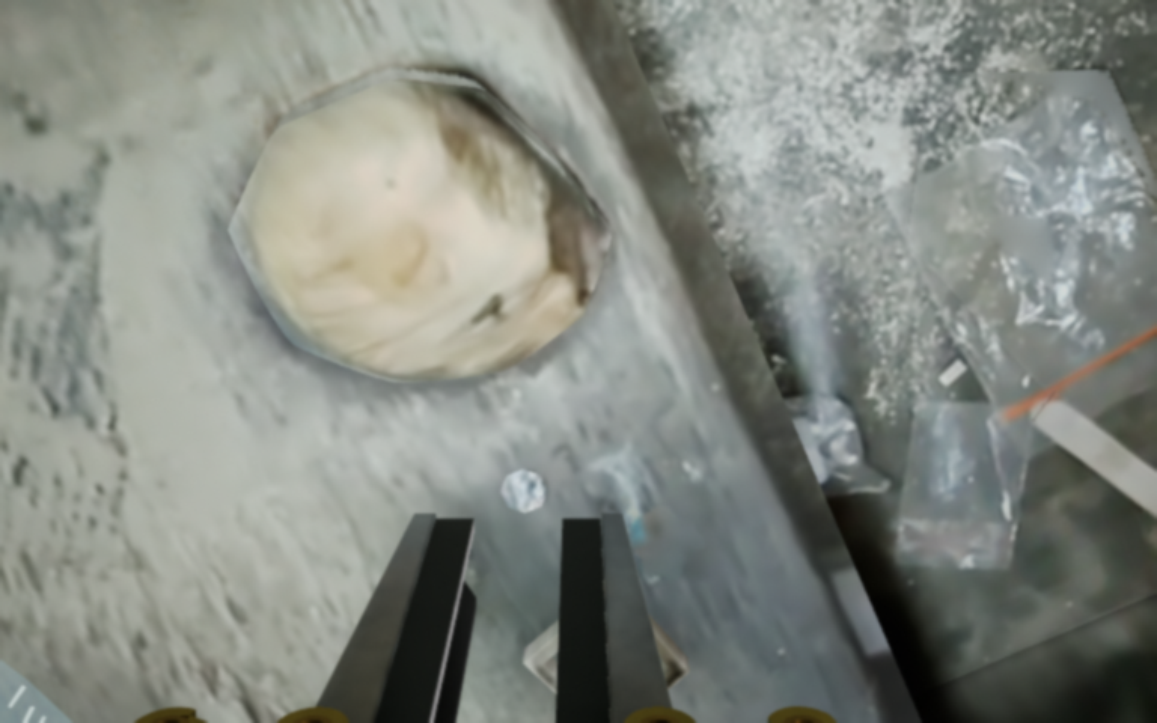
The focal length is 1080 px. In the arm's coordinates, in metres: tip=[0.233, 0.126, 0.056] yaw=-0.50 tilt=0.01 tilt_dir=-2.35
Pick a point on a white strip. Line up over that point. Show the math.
White strip: at (1085, 431)
Where the gripper would land: (525, 511)
Gap right in the image ≈ 0.173 m
Gap up in the image ≈ -0.021 m (measured parallel to the ground, though from here the point appears above the landing spot)
Image right, in the arm's axes = (cos(yaw), sin(yaw)) = (cos(-0.50), sin(-0.50)) = (0.878, -0.479)
Image up, in the arm's axes = (-sin(yaw), cos(yaw)) = (0.479, 0.878)
Move = gap right · image right + gap up · image up = 0.173 · (0.878, -0.479) + (-0.021) · (0.479, 0.878) = (0.142, -0.101) m
Goal = tip + move = (0.233, 0.126) + (0.142, -0.101) = (0.375, 0.025) m
Length of the move = √(0.142² + (-0.101)²) = 0.174 m
Lined up already (within 0.02 m)? 0.174 ≥ 0.02, so no
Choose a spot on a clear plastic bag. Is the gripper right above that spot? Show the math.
Clear plastic bag: at (1035, 204)
Where the gripper would land: (525, 511)
Gap right in the image ≈ 0.148 m
Gap up in the image ≈ 0.052 m
Image right, in the arm's axes = (cos(yaw), sin(yaw)) = (cos(-0.50), sin(-0.50)) = (0.878, -0.479)
Image up, in the arm's axes = (-sin(yaw), cos(yaw)) = (0.479, 0.878)
Move = gap right · image right + gap up · image up = 0.148 · (0.878, -0.479) + 0.052 · (0.479, 0.878) = (0.155, -0.025) m
Goal = tip + move = (0.233, 0.126) + (0.155, -0.025) = (0.388, 0.101) m
Length of the move = √(0.155² + (-0.025)²) = 0.157 m
Lined up (within 0.02 m)? 0.157 ≥ 0.02, so no
